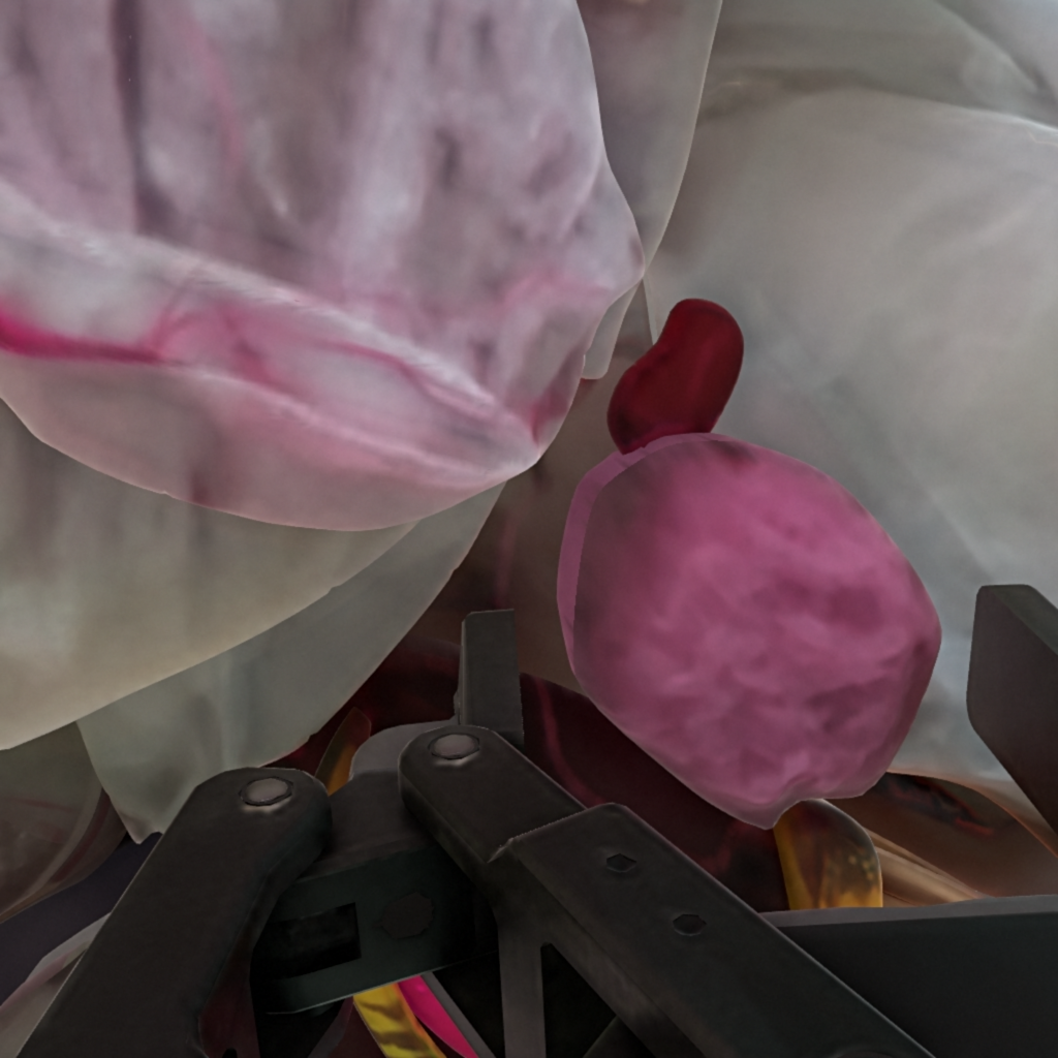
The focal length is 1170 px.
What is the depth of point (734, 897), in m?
0.087
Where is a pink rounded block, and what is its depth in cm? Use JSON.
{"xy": [725, 673], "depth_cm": 15.4}
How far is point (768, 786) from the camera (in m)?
0.151
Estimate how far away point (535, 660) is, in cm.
23.6
